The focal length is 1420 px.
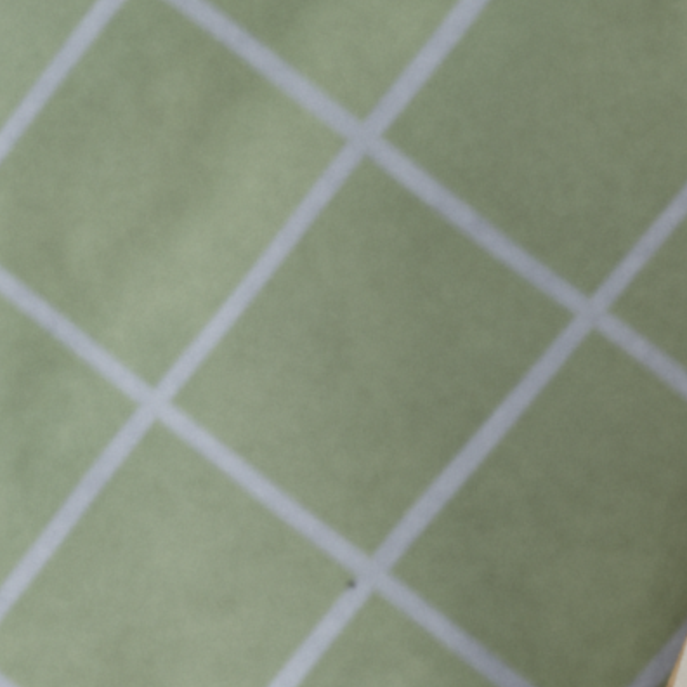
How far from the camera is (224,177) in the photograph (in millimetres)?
200

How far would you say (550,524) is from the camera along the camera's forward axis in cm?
20.0

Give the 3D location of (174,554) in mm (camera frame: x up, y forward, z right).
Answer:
(-30, 202, -24)

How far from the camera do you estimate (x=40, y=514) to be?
0.20m

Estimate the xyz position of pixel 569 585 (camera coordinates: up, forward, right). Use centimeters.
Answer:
(-3.4, 20.0, 3.2)

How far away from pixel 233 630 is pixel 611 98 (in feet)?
0.30

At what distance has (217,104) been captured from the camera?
7.86 inches

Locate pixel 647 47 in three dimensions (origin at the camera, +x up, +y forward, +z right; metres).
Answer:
(0.040, 0.197, 0.042)

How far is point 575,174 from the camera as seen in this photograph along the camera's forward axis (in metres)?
0.20

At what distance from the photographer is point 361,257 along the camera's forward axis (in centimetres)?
20.0

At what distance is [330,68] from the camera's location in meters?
0.20

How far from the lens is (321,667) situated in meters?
0.20

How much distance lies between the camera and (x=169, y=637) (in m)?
0.20
